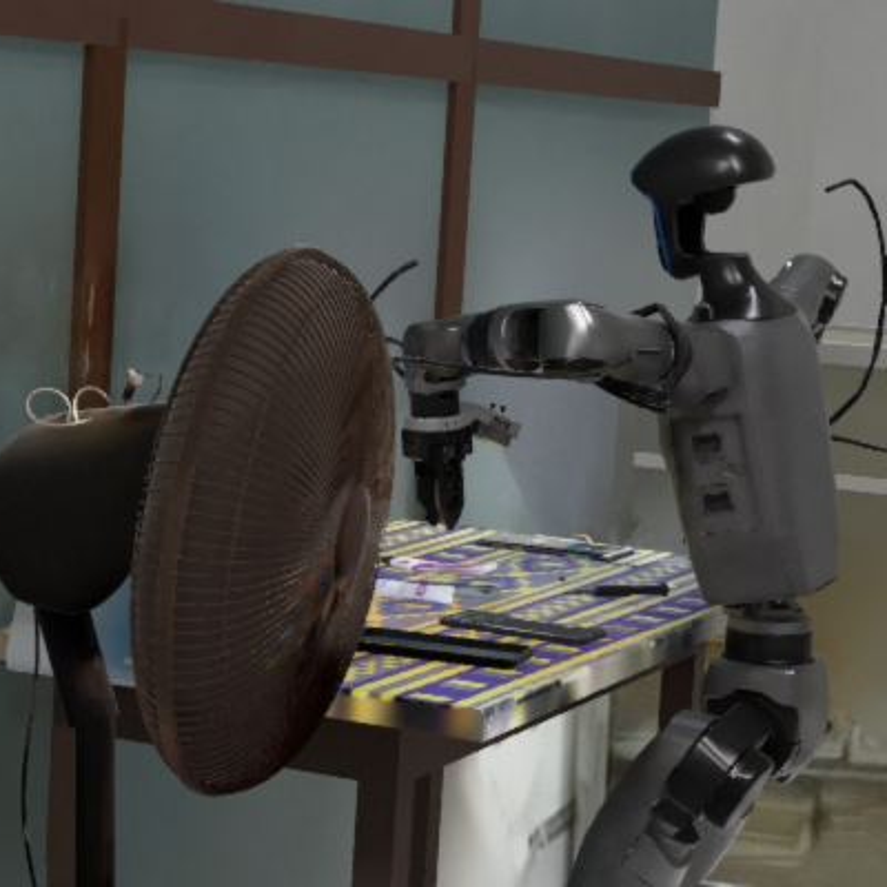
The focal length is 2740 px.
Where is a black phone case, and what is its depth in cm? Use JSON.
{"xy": [466, 648], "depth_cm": 267.0}
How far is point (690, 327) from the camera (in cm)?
267.9
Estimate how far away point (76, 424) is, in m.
2.231
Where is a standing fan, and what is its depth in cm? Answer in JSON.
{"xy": [280, 564], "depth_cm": 205.2}
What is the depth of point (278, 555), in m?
2.047
